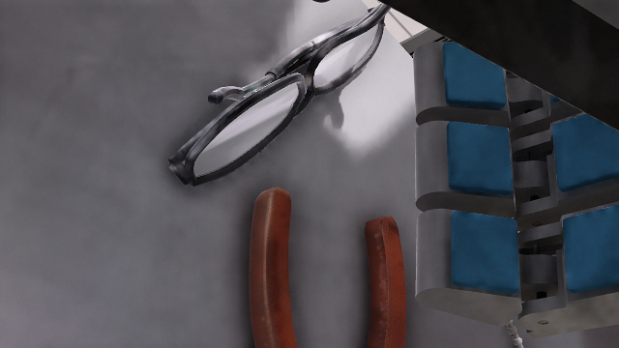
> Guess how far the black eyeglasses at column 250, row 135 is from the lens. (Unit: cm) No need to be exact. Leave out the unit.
35
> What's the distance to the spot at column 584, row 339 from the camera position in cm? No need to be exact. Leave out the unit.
45
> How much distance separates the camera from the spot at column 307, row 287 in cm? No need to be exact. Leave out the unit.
35
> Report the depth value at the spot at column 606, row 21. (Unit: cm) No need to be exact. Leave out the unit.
14
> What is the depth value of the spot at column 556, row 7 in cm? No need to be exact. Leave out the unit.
14
